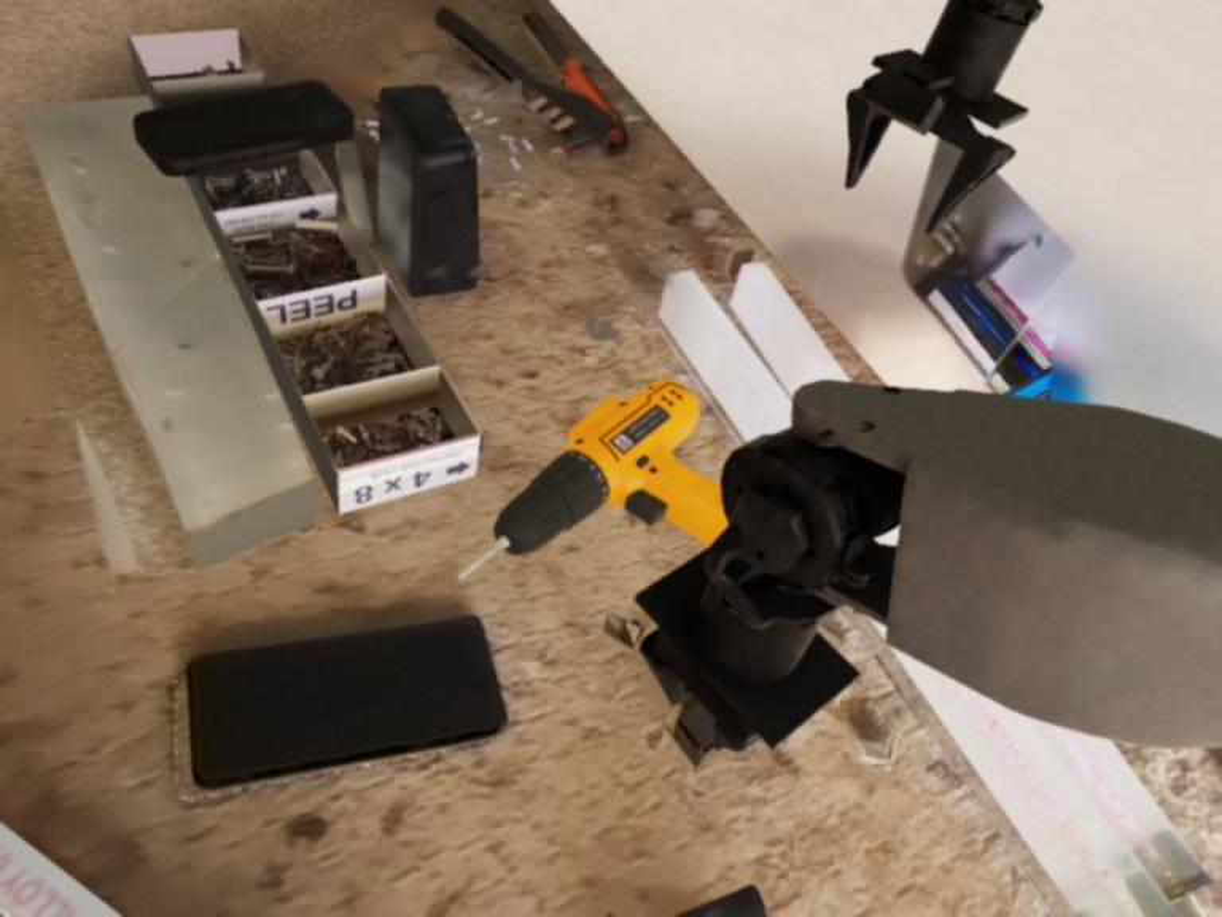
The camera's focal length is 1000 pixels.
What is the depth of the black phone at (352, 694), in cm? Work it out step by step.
True span ≈ 16.7 cm
Edges: (189, 725), (494, 668)
Apparent span = √((494 − 189)² + (725 − 668)²) = 310 px
Distance = focal length × true span ÷ apparent span = 1000 × 16.7 ÷ 310 = 53.9 cm
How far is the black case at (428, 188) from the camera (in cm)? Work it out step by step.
True span ≈ 16.0 cm
Edges: (428, 84), (428, 295)
Apparent span = 295 − 84 = 211 px
Distance = focal length × true span ÷ apparent span = 1000 × 16.0 ÷ 211 = 75.8 cm
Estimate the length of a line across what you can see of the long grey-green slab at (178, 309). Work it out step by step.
True span ≈ 9.6 cm
Edges: (102, 342), (235, 286)
Apparent span = √((235 − 102)² + (342 − 286)²) = 144 px
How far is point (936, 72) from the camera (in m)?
0.666
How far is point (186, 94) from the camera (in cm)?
89.3
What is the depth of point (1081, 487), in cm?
33.9
